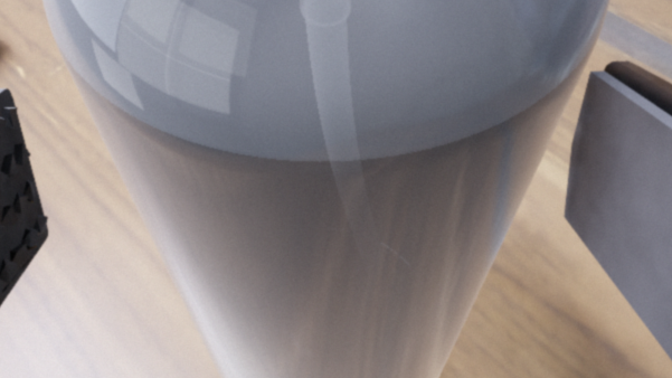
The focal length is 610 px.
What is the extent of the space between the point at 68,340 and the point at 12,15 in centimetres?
15.7

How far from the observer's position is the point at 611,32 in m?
0.254

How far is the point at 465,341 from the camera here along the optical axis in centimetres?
18.0

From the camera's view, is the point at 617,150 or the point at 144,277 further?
the point at 144,277

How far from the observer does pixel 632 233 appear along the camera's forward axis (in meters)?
0.078

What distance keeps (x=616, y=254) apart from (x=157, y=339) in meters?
0.137

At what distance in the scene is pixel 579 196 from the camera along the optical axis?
9.3 cm

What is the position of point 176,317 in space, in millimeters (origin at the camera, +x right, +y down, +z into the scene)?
(-48, 39, 183)

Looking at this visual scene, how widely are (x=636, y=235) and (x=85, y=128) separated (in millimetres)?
199

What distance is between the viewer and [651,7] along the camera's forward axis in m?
0.263

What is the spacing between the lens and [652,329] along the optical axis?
0.244ft

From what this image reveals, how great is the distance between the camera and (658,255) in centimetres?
7.2

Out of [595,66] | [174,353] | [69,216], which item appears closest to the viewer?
[174,353]

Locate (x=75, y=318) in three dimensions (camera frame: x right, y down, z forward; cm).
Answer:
(-7.9, 3.9, 18.3)

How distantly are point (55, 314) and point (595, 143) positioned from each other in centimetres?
16.2

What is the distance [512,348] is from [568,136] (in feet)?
0.280

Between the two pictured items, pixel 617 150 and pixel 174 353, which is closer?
pixel 617 150

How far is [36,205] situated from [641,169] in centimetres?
8.5

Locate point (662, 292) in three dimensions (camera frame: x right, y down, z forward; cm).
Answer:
(3.8, 1.2, 7.2)

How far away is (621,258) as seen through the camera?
81mm

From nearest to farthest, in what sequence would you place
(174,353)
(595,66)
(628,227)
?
(628,227), (174,353), (595,66)

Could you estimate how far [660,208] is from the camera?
0.071m

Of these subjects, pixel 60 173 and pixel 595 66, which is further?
pixel 595 66
